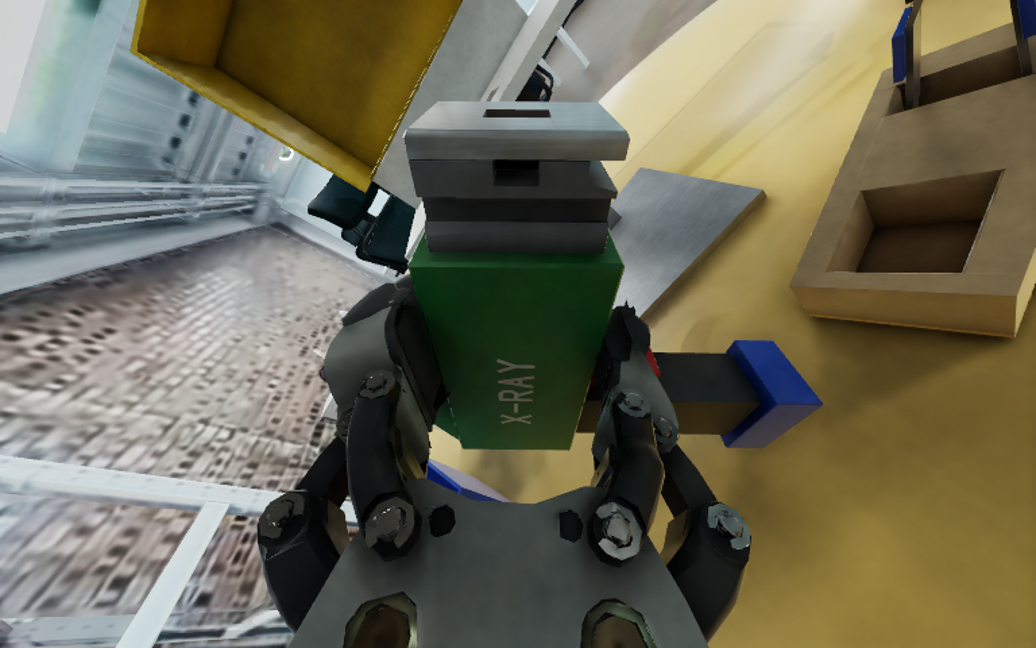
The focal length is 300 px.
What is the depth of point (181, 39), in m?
0.23
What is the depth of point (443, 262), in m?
0.08
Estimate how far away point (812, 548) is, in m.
0.15
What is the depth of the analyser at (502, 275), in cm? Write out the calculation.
True size ≈ 5.9 cm
Edges: (410, 274), (621, 277)
Size in pixels = √((621 - 410)² + (277 - 274)²) = 211 px
Distance = focal length × true size / size in pixels = 300 × 5.9 / 211 = 8.4 cm
